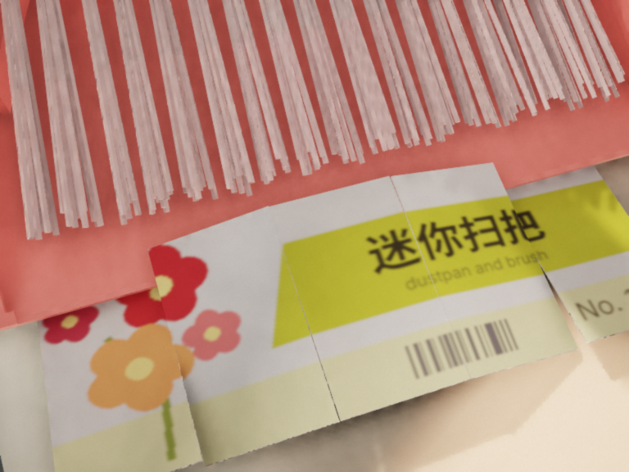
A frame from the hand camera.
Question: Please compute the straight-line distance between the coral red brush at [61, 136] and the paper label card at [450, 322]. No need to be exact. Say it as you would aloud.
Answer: Eight centimetres.

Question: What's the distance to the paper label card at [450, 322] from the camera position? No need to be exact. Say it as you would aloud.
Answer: Twelve centimetres.

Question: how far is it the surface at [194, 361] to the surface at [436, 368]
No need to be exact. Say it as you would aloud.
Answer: Four centimetres.

